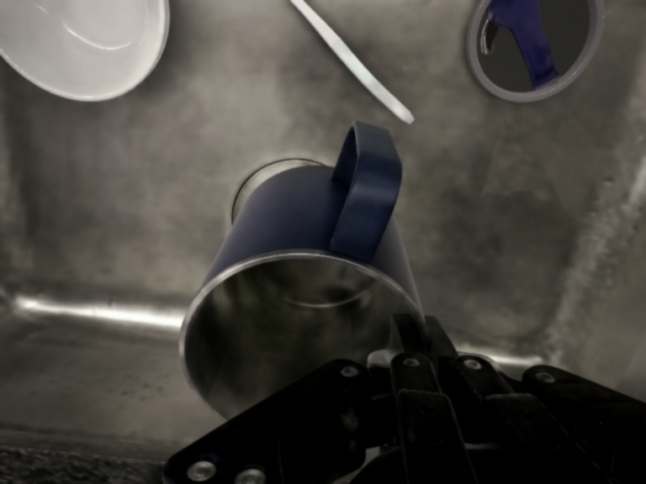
Q: distance between point (335, 98) and the white spoon at (354, 65) (centimeters)? Format: JSON
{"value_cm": 2.9}
Let me check the distance from point (115, 51) to point (28, 465). Give it in centimeters. Format: JSON
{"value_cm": 30.2}
Distance, point (267, 174) to point (141, 407) (centimeters)? Format: JSON
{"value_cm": 21.2}
